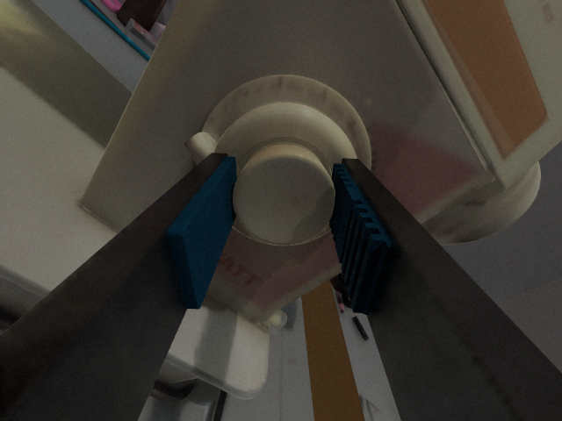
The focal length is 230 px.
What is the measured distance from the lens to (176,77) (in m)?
0.087

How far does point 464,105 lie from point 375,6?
49 mm

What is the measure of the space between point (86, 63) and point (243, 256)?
208mm

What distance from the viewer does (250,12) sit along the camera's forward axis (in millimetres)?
77

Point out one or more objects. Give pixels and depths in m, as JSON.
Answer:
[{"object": "turquoise rod", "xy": [86, 3], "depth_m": 0.397}]

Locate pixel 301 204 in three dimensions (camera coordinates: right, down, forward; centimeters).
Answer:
(0.7, -0.2, 7.7)

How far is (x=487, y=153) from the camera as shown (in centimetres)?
9.6

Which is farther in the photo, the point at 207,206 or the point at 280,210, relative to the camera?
the point at 280,210

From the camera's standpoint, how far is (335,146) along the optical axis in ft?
0.266

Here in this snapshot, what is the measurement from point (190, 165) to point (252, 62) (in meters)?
0.049

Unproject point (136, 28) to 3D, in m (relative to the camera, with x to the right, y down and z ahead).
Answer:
(-0.277, -0.350, 0.449)

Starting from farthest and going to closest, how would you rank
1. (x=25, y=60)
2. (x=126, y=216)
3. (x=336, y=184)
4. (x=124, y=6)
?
1. (x=124, y=6)
2. (x=25, y=60)
3. (x=126, y=216)
4. (x=336, y=184)

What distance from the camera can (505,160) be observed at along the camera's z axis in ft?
0.325

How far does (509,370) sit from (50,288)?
0.128 metres

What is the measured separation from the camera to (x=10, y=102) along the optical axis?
0.120m

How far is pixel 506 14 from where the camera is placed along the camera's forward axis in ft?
0.263

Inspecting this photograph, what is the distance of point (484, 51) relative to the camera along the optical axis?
83 millimetres

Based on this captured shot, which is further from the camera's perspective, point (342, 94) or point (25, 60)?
point (25, 60)
